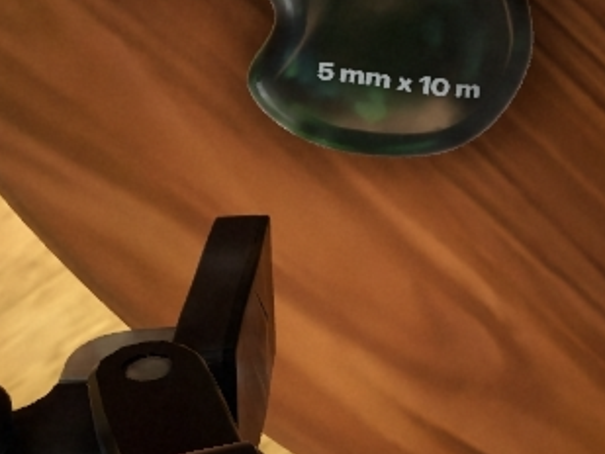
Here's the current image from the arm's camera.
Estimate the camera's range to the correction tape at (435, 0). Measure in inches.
Around 9.8 inches
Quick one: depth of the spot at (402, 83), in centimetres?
Around 25.3 centimetres
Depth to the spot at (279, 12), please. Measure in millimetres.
Around 255 millimetres
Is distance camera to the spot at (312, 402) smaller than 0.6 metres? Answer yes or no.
Yes
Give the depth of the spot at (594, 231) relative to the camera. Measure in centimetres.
Around 28.3 centimetres
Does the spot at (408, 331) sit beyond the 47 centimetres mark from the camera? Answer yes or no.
No
